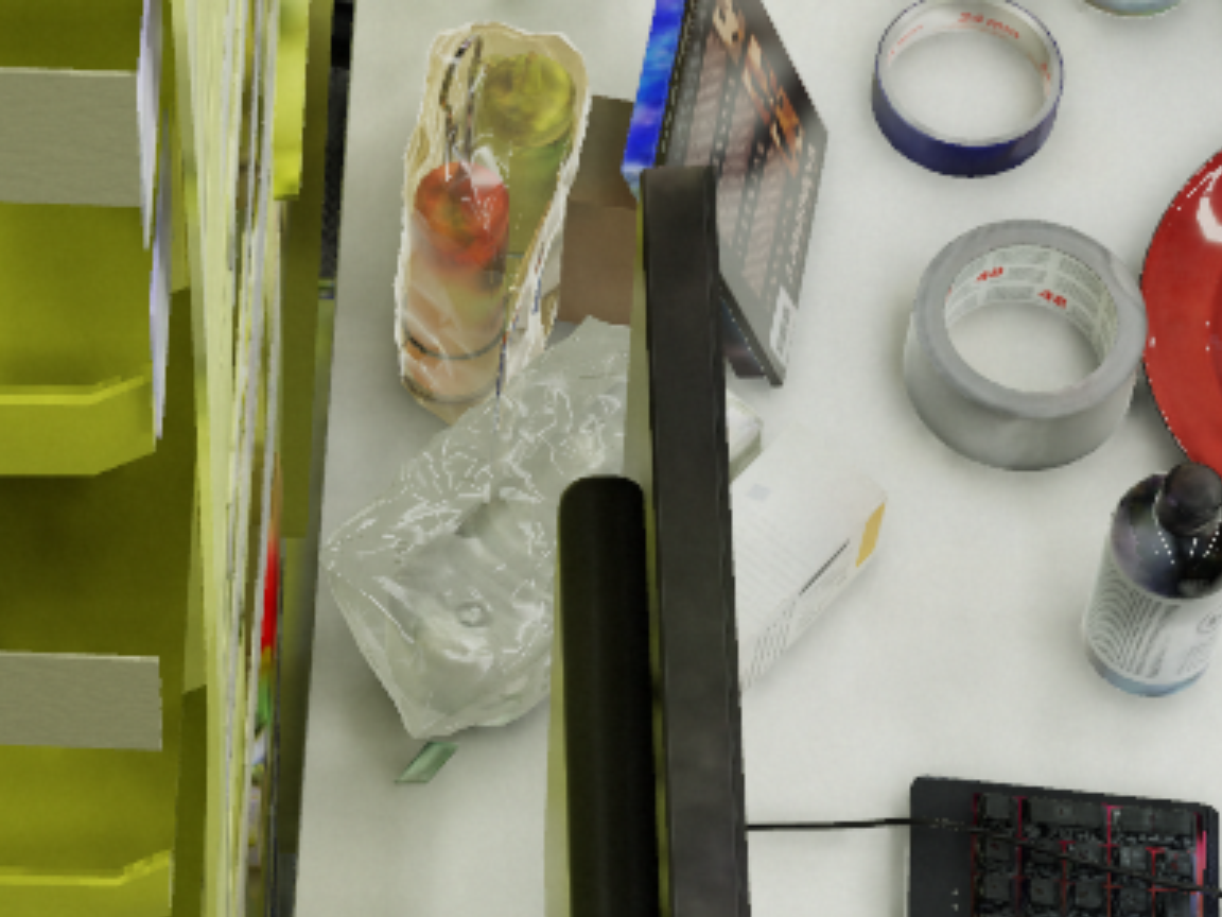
Q1. How wide do my fingers need to spread to hold the grey duct tape roll located at (981,405)? Give it in feet.
A1. 0.3 ft

Q2. How far are the dark bottle located at (1169,632) and the small tape roll located at (1010,27) from each other? Give it in feet.
A2. 1.1 ft

Q3. Determine the distance from the grey duct tape roll located at (981,405) to the black monitor located at (682,915). Give it in feet.
A3. 2.2 ft

